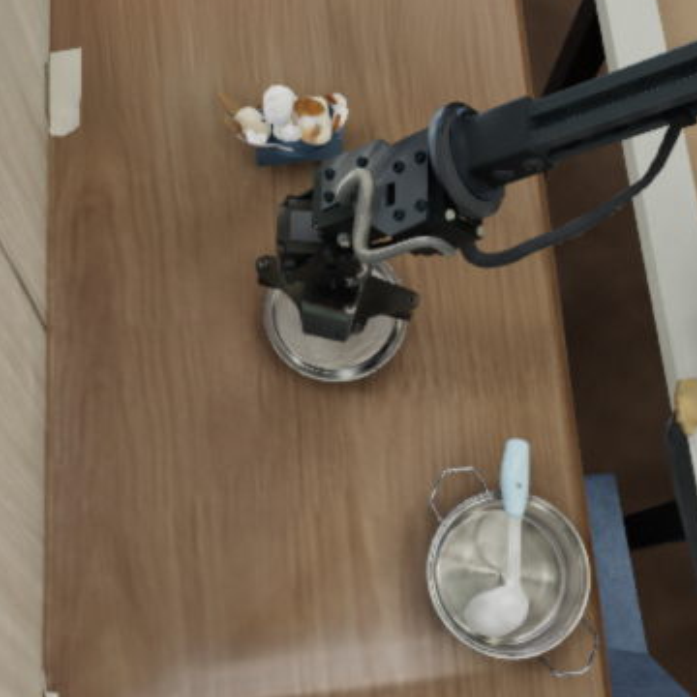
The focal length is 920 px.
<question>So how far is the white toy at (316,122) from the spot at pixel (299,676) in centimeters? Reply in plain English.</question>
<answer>Somewhere around 36.4 cm.</answer>
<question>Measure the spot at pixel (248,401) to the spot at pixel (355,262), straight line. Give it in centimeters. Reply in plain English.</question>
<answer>Estimated: 19.0 cm.</answer>
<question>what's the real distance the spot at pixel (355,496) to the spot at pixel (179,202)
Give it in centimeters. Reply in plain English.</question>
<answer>That's roughly 24.5 cm.</answer>
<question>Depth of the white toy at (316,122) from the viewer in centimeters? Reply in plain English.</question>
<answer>Roughly 63.3 cm.</answer>
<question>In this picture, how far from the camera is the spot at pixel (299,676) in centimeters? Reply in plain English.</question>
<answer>That's 57.9 cm.</answer>
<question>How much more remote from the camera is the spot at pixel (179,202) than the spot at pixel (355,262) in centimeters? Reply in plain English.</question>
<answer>by 19.6 cm</answer>
